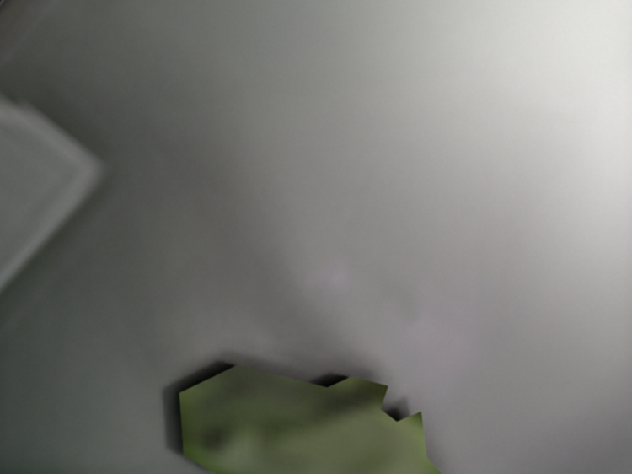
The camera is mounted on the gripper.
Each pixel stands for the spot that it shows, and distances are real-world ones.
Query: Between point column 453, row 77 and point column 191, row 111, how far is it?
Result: Approximately 3.4 cm
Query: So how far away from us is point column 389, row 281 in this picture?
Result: Approximately 11.9 cm
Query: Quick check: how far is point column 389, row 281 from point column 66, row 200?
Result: Approximately 4.6 cm
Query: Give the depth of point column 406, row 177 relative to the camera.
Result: Approximately 11.2 cm
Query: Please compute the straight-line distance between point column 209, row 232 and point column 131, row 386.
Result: Approximately 2.8 cm
